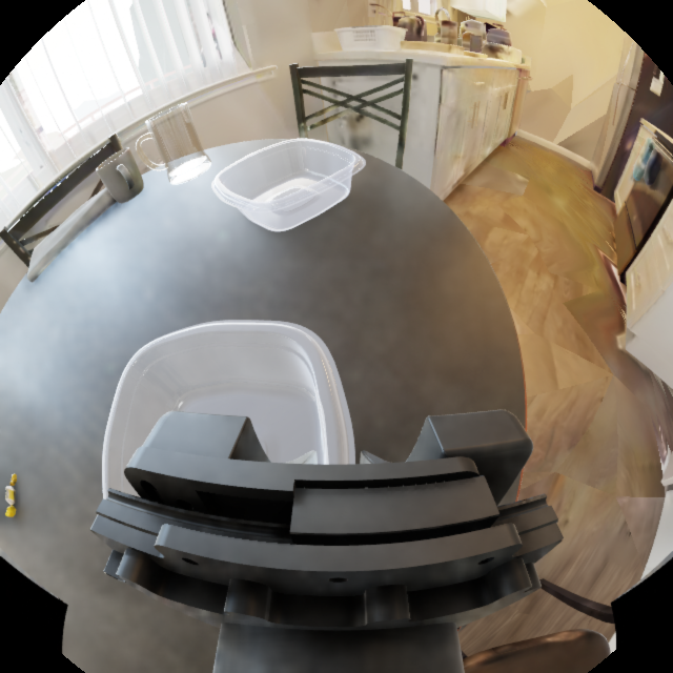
1. I wonder if the clear glass mug at (171, 139) is further away from the camera than the chair at (298, 90).
(A) No
(B) Yes
A
2. From the chair at (298, 90), how far is the clear glass mug at (171, 139)?
(A) 1.491 metres
(B) 0.729 metres
(C) 0.356 metres
B
3. Which is nearer to us in this shot, the gray mug at (114, 175) or pixel (313, 94)?
(A) the gray mug at (114, 175)
(B) pixel (313, 94)
A
4. Say how far the empty clear plastic container at (297, 194) is from the gray mug at (114, 175).
(A) 1.999 metres
(B) 0.482 metres
(C) 0.981 metres
B
5. Which is the more faraway one, the empty clear plastic container at (297, 194) or pixel (610, 413)?
(A) pixel (610, 413)
(B) the empty clear plastic container at (297, 194)
A
